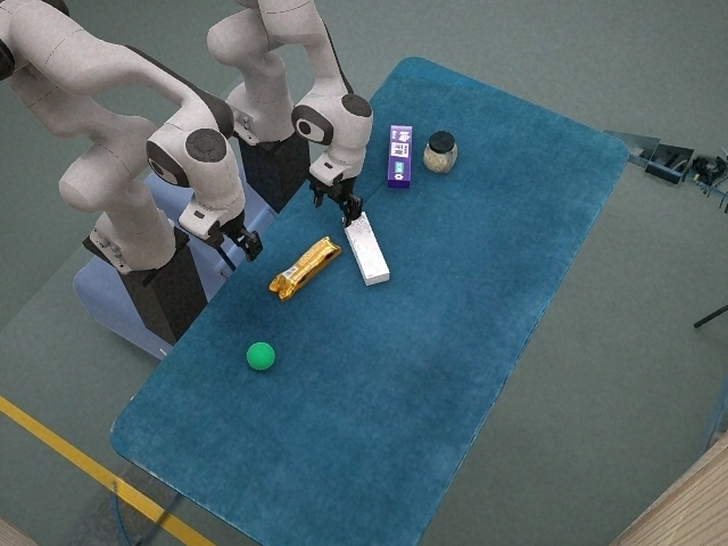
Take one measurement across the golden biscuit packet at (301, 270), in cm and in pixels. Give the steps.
True size ≈ 19.0 cm
Endpoints: (276, 293), (332, 243)
Apparent size = √((332 - 276)² + (293 - 243)²) = 75 px
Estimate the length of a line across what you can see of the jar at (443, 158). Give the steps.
True size ≈ 8.9 cm
Endpoints: (423, 157), (455, 159)
Apparent size = √((455 - 423)² + (159 - 157)²) = 32 px
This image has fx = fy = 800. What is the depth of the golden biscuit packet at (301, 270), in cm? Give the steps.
Depth = focal length × true size / apparent size = 800 × 19.0 / 75 = 202.7 cm
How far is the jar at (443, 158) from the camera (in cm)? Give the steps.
Depth = focal length × true size / apparent size = 800 × 8.9 / 32 = 222.5 cm
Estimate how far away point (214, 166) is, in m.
1.375
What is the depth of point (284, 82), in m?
2.069
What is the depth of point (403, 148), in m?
2.162
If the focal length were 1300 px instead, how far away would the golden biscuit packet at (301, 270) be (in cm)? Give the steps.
Depth = focal length × true size / apparent size = 1300 × 19.0 / 75 = 329.3 cm
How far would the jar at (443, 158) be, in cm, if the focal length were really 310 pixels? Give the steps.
Depth = focal length × true size / apparent size = 310 × 8.9 / 32 = 86.2 cm
